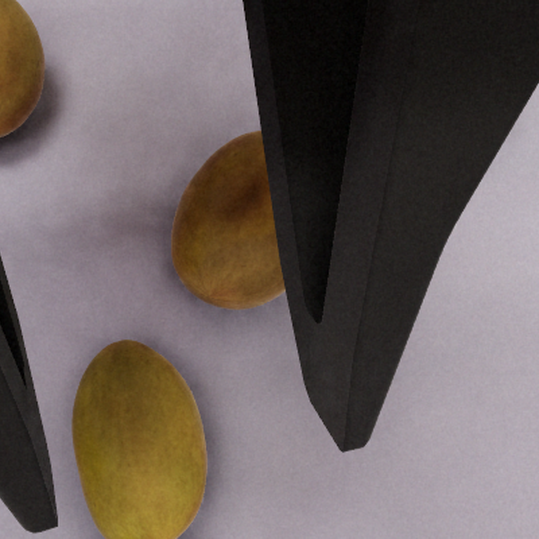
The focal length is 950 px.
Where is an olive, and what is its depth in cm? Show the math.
Pixel: (125, 427)
Edge pixels: (72, 439), (204, 439)
Size in the image = 204 - 72 = 132 px
Physical size ≈ 2.1 cm
Distance from the camera = focal length * physical size / size in the image = 950 * 2.1 / 132 = 15.1 cm
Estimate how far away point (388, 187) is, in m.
0.081
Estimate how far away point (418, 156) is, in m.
0.079
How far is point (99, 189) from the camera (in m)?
0.199
